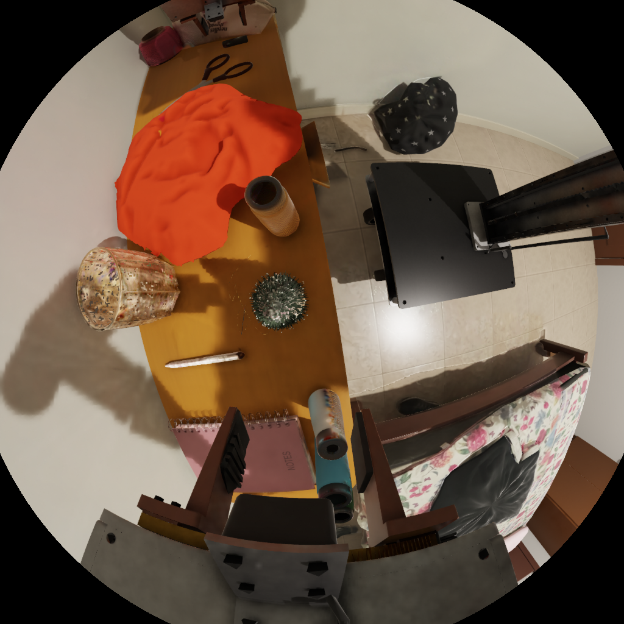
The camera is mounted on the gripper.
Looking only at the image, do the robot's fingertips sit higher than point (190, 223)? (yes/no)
No.

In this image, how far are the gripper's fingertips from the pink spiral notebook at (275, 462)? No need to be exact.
0.25 metres.

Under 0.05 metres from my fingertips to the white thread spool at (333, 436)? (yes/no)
No.

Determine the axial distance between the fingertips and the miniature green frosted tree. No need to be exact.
0.05 metres.

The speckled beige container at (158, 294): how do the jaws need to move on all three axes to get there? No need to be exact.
Left by 0.17 metres; up by 0.02 metres; forward by 0.14 metres.

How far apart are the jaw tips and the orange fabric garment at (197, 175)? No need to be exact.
0.27 metres.

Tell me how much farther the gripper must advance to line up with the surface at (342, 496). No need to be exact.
0.02 metres.

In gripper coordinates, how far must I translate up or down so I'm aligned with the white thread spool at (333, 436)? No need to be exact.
Down by 0.08 metres.

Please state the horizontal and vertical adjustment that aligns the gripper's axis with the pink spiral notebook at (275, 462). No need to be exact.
Left by 0.05 metres; down by 0.23 metres.

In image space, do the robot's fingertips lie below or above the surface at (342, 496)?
Above.

